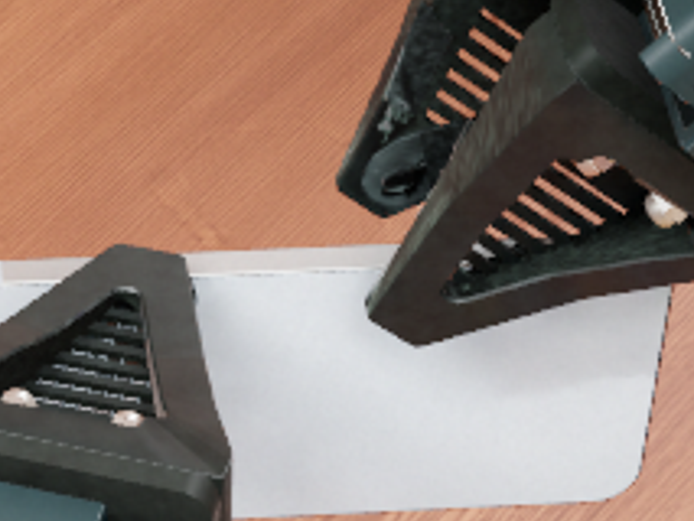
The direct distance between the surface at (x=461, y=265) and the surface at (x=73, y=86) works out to 39.2 centimeters.
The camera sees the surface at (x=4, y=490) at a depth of 54.0 centimeters.
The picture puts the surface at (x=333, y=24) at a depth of 100.6 centimeters.
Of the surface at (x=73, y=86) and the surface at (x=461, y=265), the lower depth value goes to the surface at (x=461, y=265).
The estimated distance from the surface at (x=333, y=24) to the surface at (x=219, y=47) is 3.7 centimeters.
